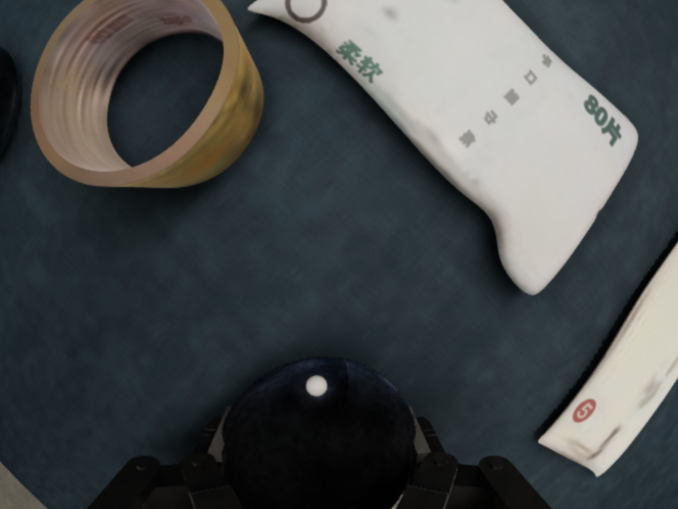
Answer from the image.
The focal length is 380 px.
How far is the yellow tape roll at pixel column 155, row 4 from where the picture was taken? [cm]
12.6 centimeters
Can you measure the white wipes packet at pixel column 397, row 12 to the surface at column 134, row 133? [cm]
13.9 centimeters
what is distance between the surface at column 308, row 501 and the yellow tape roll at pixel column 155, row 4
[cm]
19.7 centimeters
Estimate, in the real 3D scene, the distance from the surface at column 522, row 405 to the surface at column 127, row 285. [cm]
23.4 centimeters
